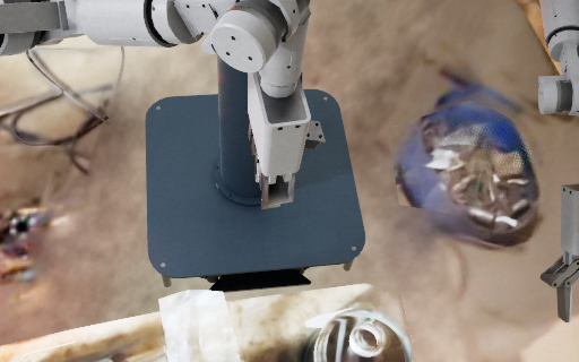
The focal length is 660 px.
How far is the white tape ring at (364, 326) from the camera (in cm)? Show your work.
True span ≈ 4.5 cm
Edges: (365, 323), (365, 357)
Span in the image = 357 - 323 = 34 px
Depth = focal length × true span / span in the image = 660 × 4.5 / 34 = 87.4 cm
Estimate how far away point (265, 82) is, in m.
0.61
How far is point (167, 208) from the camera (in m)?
1.61
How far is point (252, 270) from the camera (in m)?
1.55
